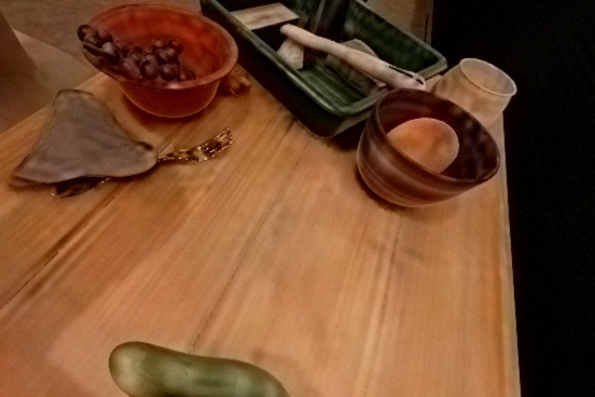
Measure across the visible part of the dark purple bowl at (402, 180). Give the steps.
True span ≈ 14.0 cm
Edges: (402, 205), (453, 102)
Span in the image = √((453 - 402)² + (205 - 102)²) = 115 px
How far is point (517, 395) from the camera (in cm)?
24.8
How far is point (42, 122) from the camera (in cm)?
30.1
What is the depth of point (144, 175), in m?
0.29
